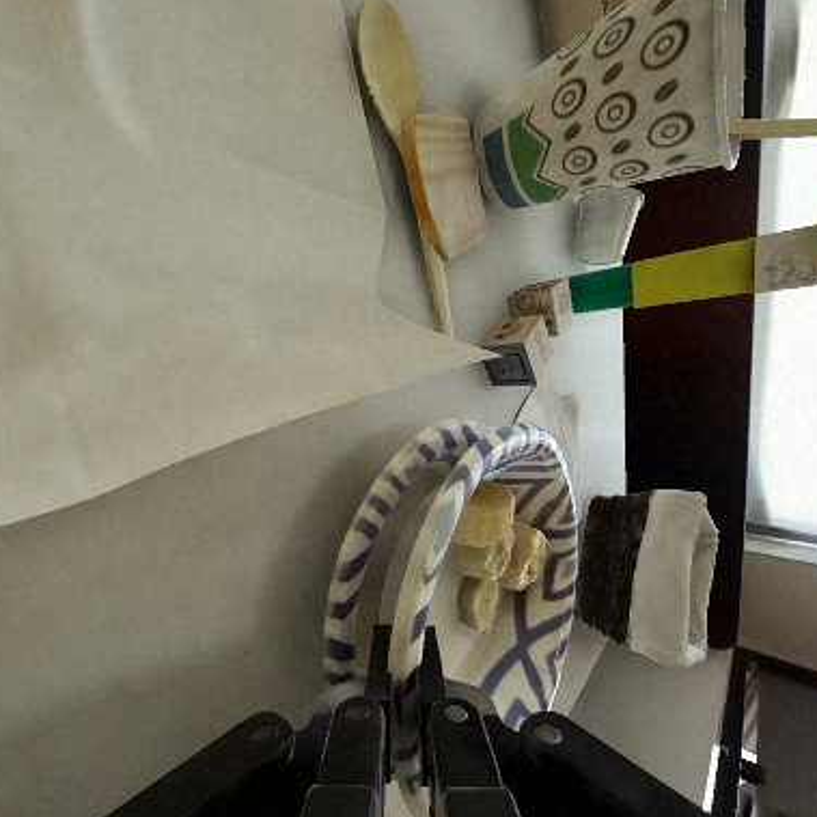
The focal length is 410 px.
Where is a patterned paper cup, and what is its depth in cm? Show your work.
Position in the image: (563, 123)
Endpoints: (588, 28), (701, 170)
Size in the image = √((701 − 588)² + (170 − 28)²) = 181 px
True size ≈ 8.3 cm
Depth = focal length × true size / size in the image = 410 × 8.3 / 181 = 18.8 cm
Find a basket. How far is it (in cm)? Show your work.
Position in the image: (626, 548)
Endpoints: (637, 652), (654, 489)
Size in the image = √((654 − 637)² + (652 − 489)²) = 164 px
True size ≈ 13.6 cm
Depth = focal length × true size / size in the image = 410 × 13.6 / 164 = 34.0 cm
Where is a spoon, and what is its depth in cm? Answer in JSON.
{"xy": [384, 52], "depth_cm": 17.7}
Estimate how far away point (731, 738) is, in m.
0.807
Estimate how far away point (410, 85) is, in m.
0.187
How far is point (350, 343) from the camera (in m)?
0.137
